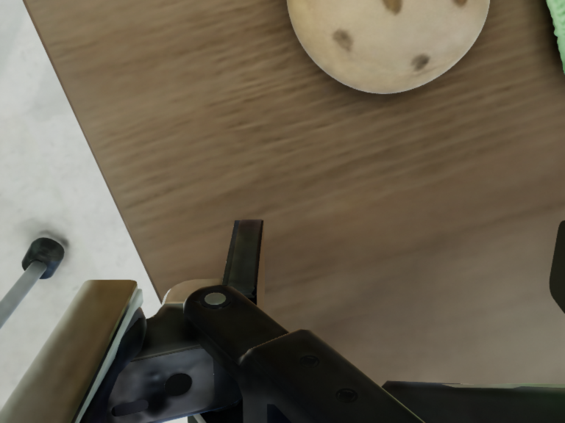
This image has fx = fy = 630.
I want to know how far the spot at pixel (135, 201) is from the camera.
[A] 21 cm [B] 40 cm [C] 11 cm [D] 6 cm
A
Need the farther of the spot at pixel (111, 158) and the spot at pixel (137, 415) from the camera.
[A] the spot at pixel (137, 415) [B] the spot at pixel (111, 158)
B
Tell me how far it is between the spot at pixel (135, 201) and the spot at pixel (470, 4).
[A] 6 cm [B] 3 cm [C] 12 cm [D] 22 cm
C
